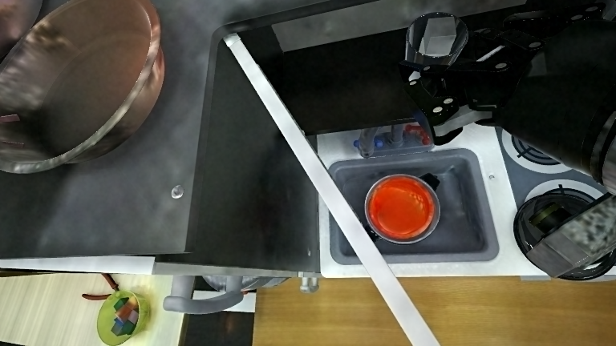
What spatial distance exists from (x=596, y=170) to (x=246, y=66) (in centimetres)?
19.6

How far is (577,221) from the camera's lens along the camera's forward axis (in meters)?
0.167

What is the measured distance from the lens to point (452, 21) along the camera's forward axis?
0.234 metres

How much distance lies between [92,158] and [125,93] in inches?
1.87

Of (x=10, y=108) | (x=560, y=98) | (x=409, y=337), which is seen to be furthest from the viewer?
(x=10, y=108)

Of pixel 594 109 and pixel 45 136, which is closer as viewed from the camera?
pixel 594 109

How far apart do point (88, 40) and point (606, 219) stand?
0.352m

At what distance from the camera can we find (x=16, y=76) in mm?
189

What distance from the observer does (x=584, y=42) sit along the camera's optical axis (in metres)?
0.137

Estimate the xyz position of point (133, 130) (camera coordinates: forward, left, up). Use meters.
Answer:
(0.162, 0.100, 0.025)

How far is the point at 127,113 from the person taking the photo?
0.149m

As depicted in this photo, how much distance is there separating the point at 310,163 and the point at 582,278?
459mm

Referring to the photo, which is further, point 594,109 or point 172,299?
point 172,299

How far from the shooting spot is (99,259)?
0.509ft

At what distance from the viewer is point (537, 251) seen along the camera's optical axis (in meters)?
0.185

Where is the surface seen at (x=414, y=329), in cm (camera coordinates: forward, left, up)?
(11.1, -4.2, -6.2)

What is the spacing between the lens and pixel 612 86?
0.122m

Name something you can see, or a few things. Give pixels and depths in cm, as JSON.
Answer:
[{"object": "faucet", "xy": [369, 138], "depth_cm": 36.5}, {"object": "white appliance door", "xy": [232, 297], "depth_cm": 25.7}, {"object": "green bowl", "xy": [107, 335], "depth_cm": 67.0}, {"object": "ice cube", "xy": [435, 35], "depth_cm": 23.2}, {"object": "orange bowl", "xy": [390, 202], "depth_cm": 54.4}]
